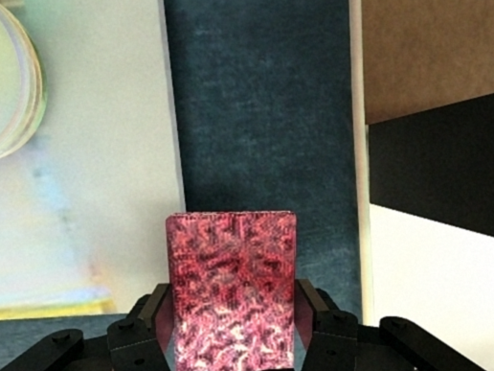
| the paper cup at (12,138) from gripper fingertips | 0.13 metres |
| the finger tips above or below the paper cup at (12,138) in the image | below |
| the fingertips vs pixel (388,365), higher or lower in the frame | higher |
